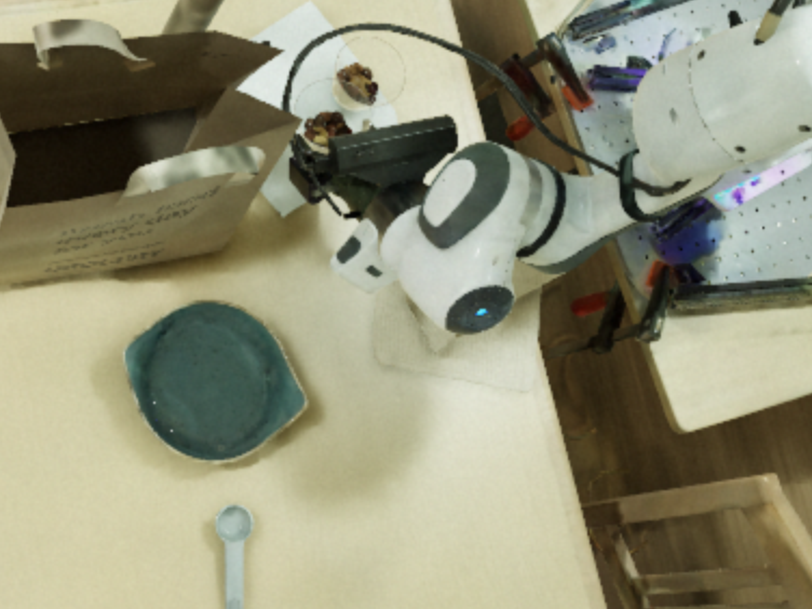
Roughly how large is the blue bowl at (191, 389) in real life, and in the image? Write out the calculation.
Physical size ~ 18.4 cm
Edges: (175, 308), (248, 455)
Size in pixels = sqrt((248 - 175)**2 + (455 - 308)**2) = 164 px
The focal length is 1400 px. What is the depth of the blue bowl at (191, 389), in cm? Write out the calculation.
Depth = focal length * physical size / size in pixels = 1400 * 18.4 / 164 = 157.1 cm
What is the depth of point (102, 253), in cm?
151.6
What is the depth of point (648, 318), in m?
1.70
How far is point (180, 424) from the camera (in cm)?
157.0
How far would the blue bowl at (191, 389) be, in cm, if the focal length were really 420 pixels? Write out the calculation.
Depth = focal length * physical size / size in pixels = 420 * 18.4 / 164 = 47.1 cm
